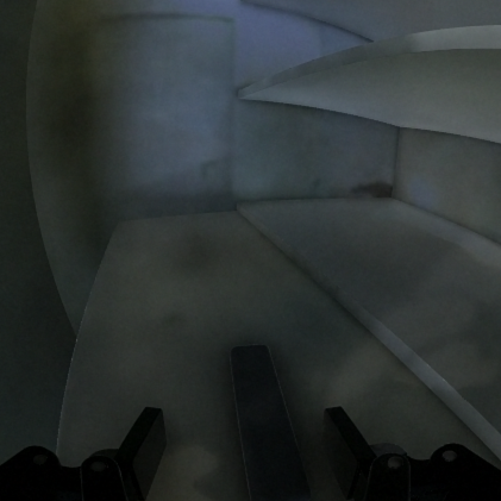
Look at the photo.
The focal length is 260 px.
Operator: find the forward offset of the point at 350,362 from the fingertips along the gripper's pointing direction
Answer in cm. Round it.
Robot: approximately 5 centimetres
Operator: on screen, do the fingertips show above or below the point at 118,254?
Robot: below
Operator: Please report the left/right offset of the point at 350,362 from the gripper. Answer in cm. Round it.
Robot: 7 centimetres to the right
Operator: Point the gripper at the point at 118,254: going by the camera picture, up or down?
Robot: up
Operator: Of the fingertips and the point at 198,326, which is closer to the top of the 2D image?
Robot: the point at 198,326
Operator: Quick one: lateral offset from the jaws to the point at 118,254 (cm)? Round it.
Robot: 15 centimetres to the left
